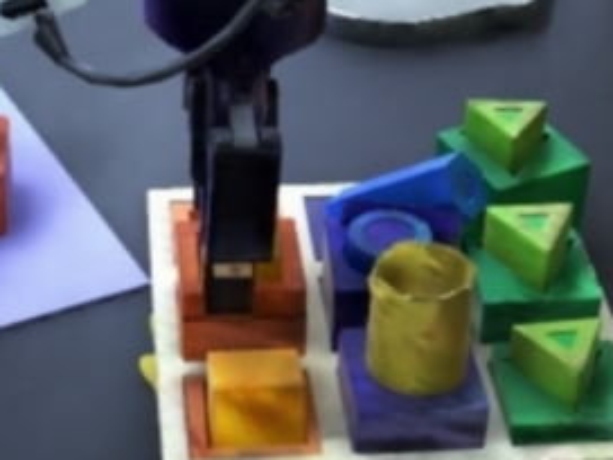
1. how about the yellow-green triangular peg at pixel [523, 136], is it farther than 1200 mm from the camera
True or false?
false
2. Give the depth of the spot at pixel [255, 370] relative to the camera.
roughly 711 mm
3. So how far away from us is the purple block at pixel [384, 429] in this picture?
roughly 702 mm
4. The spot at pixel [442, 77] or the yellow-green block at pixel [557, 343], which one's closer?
the yellow-green block at pixel [557, 343]
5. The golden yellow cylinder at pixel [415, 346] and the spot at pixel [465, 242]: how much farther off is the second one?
roughly 107 mm
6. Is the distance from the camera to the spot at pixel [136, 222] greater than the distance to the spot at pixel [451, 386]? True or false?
true
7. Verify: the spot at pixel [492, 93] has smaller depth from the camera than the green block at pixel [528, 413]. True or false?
false
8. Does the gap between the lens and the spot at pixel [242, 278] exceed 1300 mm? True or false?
false
